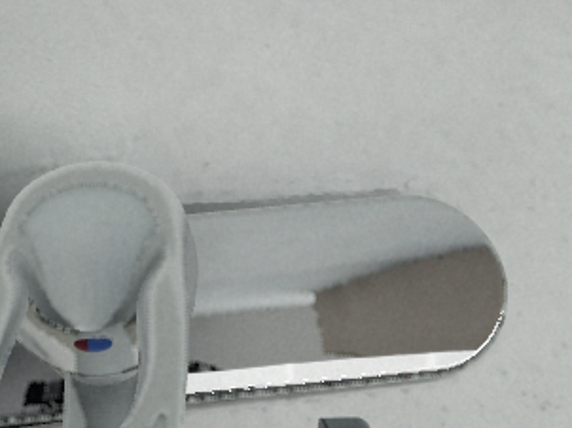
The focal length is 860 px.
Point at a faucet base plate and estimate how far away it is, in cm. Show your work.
Location: (277, 330)
Endpoints: (333, 200), (350, 387)
Apparent size = √((350 − 333)² + (387 − 200)²) = 188 px
True size ≈ 5.7 cm
Depth = focal length × true size / apparent size = 860 × 5.7 / 188 = 26.1 cm
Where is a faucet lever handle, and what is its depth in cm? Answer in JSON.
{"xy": [82, 313], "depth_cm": 16.7}
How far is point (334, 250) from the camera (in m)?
0.269
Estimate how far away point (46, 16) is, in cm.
31.4
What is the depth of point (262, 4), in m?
0.318
